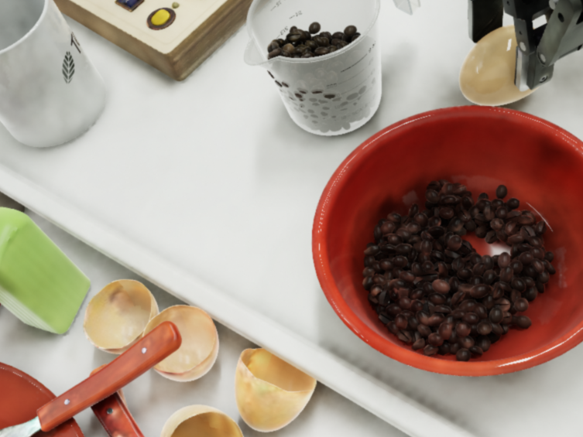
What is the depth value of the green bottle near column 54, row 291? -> 46.0 centimetres
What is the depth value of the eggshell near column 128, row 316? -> 47.0 centimetres
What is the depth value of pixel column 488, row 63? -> 46.1 centimetres
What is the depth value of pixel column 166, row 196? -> 51.6 centimetres
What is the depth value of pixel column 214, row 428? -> 41.9 centimetres
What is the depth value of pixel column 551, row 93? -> 49.4 centimetres
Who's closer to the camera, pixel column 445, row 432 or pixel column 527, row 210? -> pixel column 445, row 432
